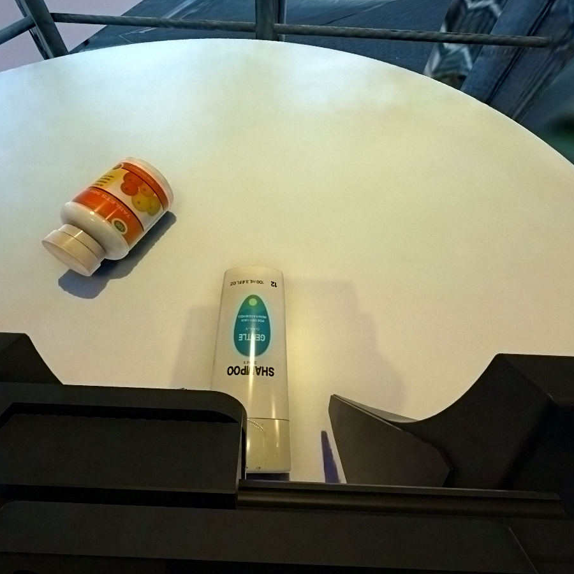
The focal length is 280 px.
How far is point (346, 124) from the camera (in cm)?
37.8
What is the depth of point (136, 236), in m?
0.230
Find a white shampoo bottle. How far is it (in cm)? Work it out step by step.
Position in the image: (245, 368)
Opposite edges: (244, 265), (249, 418)
Apparent size = sqrt((249 - 244)^2 + (418 - 265)^2) = 153 px
Real size: about 9.4 cm
Depth = focal length * real size / apparent size = 280 * 9.4 / 153 = 17.2 cm
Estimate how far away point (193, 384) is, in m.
0.183
